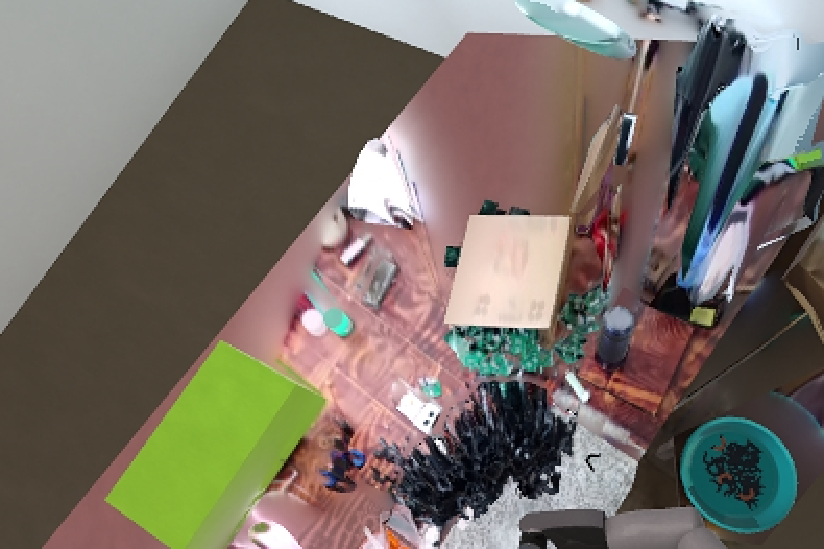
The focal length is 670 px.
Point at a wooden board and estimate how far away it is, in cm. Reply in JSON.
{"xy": [643, 391], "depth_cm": 178.1}
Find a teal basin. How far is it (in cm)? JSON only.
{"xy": [785, 493], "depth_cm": 182.6}
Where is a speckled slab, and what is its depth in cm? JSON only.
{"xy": [608, 479], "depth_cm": 169.7}
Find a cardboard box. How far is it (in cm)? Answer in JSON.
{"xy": [503, 293], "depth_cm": 171.4}
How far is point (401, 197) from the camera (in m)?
2.095
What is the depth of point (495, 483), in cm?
173.2
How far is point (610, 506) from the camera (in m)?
1.673
